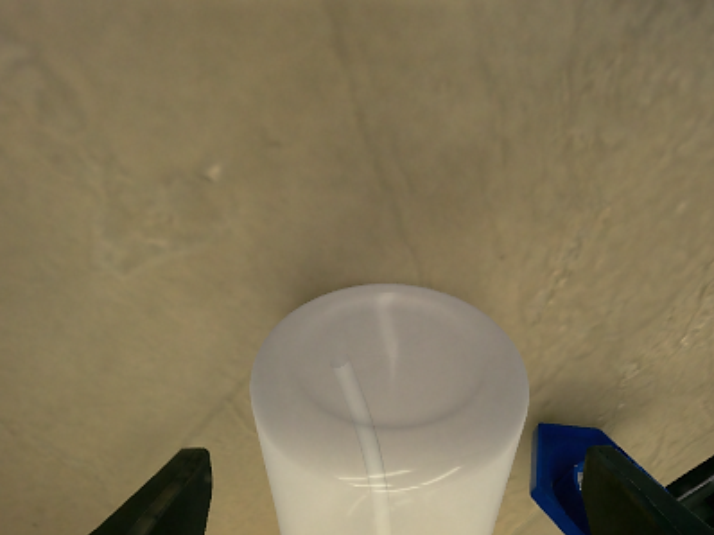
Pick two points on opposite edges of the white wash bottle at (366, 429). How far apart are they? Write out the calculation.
Actual size ≈ 4.8 cm
Opposite edges: (256, 429), (523, 429)
Size in the image = 523 - 256 = 267 px
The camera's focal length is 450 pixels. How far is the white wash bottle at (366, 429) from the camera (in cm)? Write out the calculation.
Distance = focal length × actual size / size in the image = 450 × 4.8 / 267 = 8.1 cm
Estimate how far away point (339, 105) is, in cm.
9.2
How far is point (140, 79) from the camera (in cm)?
8.3
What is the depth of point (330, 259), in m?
0.112
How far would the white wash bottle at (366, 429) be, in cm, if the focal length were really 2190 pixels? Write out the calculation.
Distance = focal length × actual size / size in the image = 2190 × 4.8 / 267 = 39.4 cm
